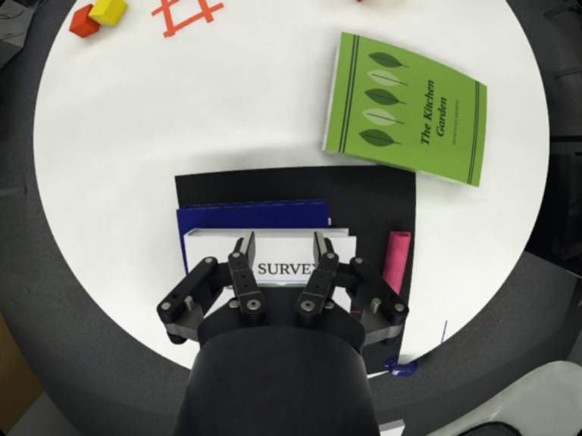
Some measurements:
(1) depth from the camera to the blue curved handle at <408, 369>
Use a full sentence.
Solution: By my estimate, the blue curved handle at <408, 369> is 40.6 cm from the camera.
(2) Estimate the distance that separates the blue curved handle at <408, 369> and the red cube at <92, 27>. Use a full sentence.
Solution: The blue curved handle at <408, 369> and the red cube at <92, 27> are 93.8 cm apart.
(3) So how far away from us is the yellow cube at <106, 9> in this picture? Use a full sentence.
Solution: The z-distance from the camera to the yellow cube at <106, 9> is 23.8 cm.
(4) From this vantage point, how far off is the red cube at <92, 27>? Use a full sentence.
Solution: The estimated depth of the red cube at <92, 27> from the camera is 26.4 cm.
